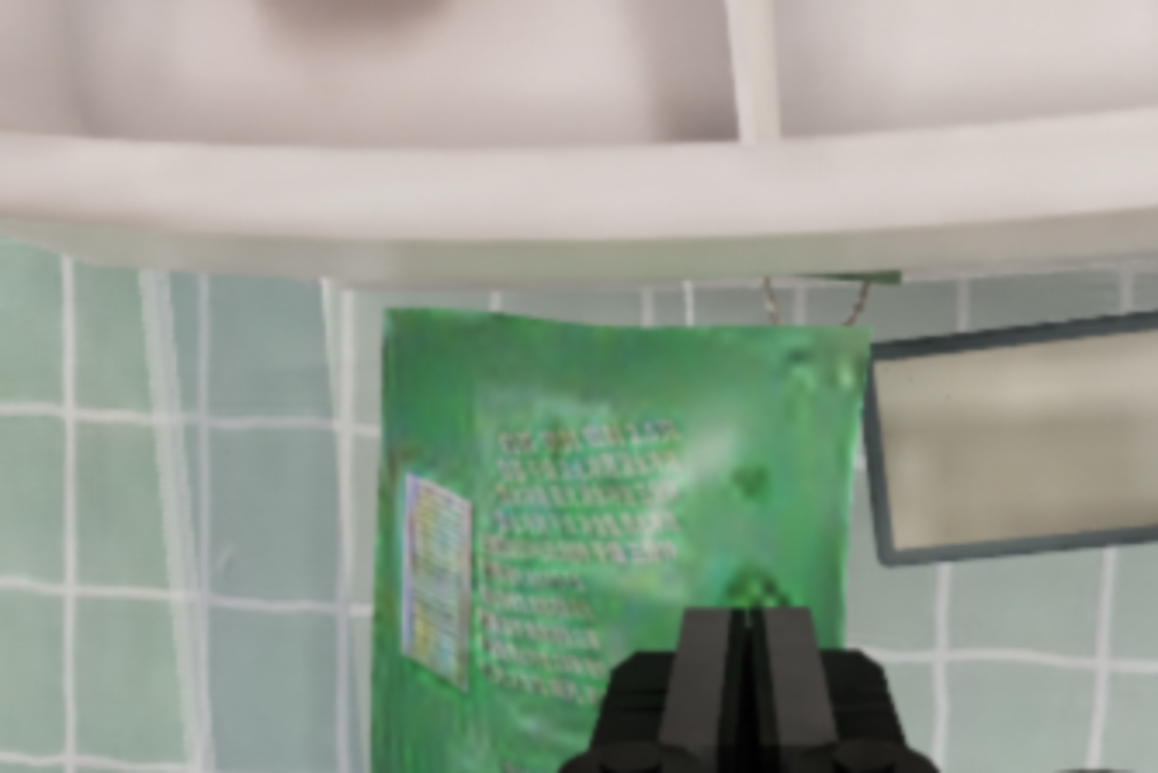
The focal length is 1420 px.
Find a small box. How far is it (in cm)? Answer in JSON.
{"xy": [955, 452], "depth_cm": 20.4}
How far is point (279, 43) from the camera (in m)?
0.165
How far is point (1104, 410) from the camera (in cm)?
20.1
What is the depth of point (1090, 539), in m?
0.203
